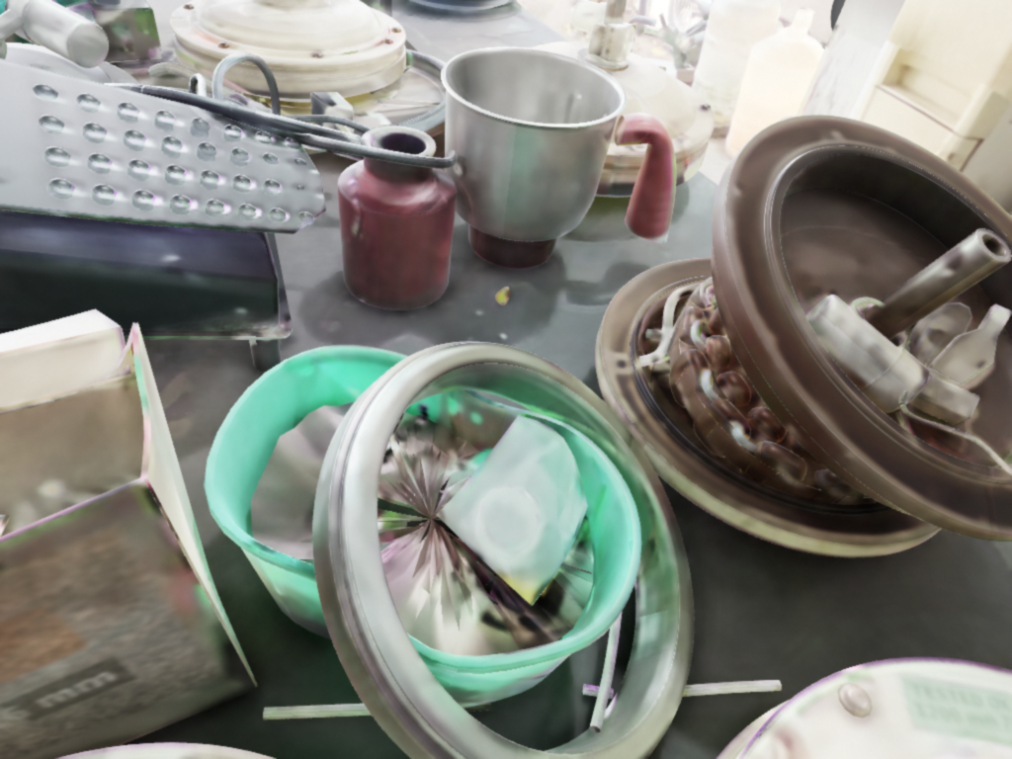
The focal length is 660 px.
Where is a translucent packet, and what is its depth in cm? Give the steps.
Position in the image: (542, 506)
Opposite edges: (483, 560), (572, 453)
Apparent size = √((572 - 483)² + (560 - 453)²) = 139 px
True size ≈ 4.9 cm
Depth = focal length × true size / apparent size = 660 × 4.9 / 139 = 23.3 cm
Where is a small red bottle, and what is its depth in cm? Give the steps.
Position in the image: (375, 208)
Opposite edges: (339, 230), (452, 240)
Apparent size = √((452 - 339)² + (240 - 230)²) = 113 px
True size ≈ 6.4 cm
Depth = focal length × true size / apparent size = 660 × 6.4 / 113 = 37.4 cm
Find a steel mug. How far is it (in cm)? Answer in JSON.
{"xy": [512, 138], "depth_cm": 35.7}
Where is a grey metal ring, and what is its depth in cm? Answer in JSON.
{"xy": [663, 642], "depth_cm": 24.9}
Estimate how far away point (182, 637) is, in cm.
19.0
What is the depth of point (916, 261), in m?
0.312
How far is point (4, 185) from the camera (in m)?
0.222
